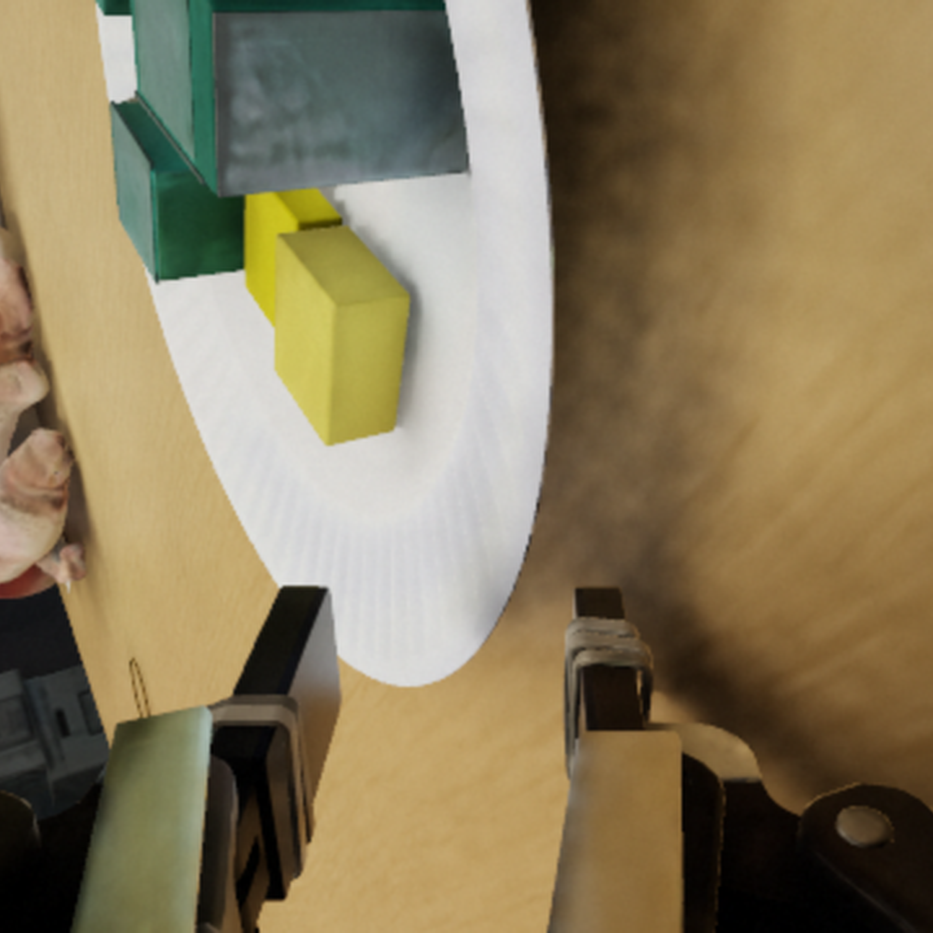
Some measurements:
> How distant is the yellow block at x=351, y=358 from the gripper fingertips?
around 6.3 cm
> Gripper frame: the surface at x=584, y=431's up/down offset from the tool axis?
2.6 cm up
> sideways move needed to align with the surface at x=584, y=431?
1.9 cm right
> What's the distance from the claw tips to the surface at x=374, y=130?
around 7.5 cm
> To point the jaws dead-on at the surface at x=485, y=561, how much should they move horizontally and vertically in the end effector's frame?
0.4 cm right / 0.9 cm up
> After going 3 cm forward, am I still short of the surface at x=584, y=431? (Y/N)
N
> How far forward until the jaws are level with the surface at x=485, y=561?
around 0.7 cm
